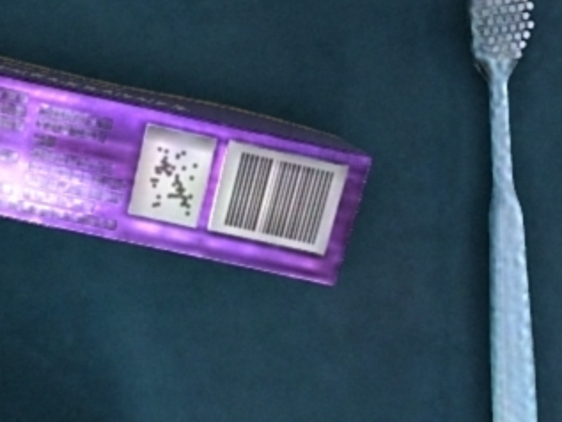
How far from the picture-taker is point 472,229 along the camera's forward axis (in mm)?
296

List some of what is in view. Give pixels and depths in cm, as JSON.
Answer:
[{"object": "light blue toothbrush", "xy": [490, 27], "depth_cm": 27.1}]

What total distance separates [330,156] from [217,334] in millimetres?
90

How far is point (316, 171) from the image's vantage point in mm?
232

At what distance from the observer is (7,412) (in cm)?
28.7

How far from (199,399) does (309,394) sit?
39mm

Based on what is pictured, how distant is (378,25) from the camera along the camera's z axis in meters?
0.277

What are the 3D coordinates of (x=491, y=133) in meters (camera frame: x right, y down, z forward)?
(0.067, -0.025, 0.287)

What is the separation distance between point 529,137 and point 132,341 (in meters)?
0.149

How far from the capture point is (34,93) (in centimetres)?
21.6

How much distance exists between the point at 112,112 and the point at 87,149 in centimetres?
1.2

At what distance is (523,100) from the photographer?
0.289m

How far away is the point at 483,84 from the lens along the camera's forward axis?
0.286 meters

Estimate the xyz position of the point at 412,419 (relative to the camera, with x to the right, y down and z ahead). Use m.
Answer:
(0.046, 0.075, 0.309)

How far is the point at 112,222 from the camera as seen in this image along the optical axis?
22.7cm
